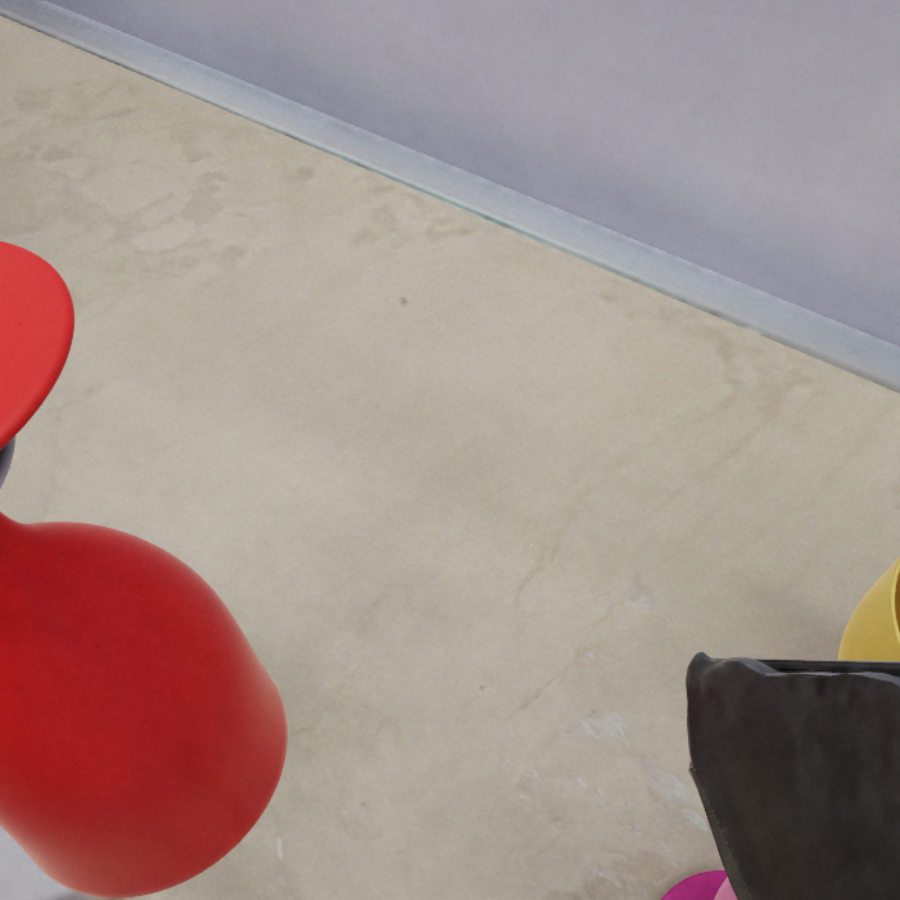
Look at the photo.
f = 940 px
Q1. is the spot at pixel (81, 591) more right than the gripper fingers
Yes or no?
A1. No.

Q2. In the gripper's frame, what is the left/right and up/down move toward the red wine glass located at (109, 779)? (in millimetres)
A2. The move is 47mm left and 107mm down.

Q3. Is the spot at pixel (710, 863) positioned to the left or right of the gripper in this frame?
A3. From what I can see, right.

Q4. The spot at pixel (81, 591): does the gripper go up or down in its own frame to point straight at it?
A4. Go down.

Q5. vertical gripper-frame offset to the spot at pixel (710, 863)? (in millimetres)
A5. Nudge it 296mm down.

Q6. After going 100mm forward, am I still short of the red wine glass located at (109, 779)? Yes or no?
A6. No.

